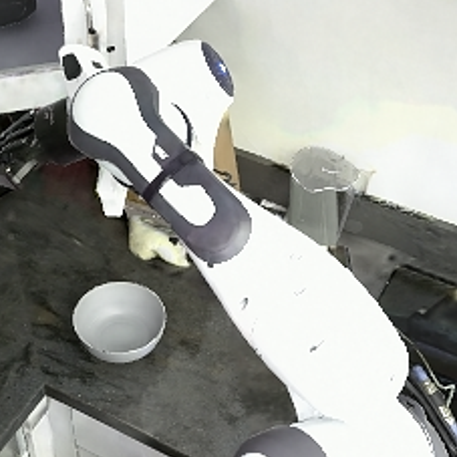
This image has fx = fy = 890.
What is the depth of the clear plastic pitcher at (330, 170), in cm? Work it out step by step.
Actual size: about 13.1 cm
Edge pixels: (289, 170), (357, 170)
Size in pixels = 357 - 289 = 68 px
Depth = focal length * actual size / size in pixels = 890 * 13.1 / 68 = 171.5 cm
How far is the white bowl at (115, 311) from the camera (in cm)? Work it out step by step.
Actual size: about 17.1 cm
Edge pixels: (72, 322), (164, 322)
Size in pixels = 164 - 72 = 92 px
Depth = focal length * actual size / size in pixels = 890 * 17.1 / 92 = 165.4 cm
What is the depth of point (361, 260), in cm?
180.4
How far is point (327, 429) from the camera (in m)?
0.722
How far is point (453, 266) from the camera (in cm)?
177.7
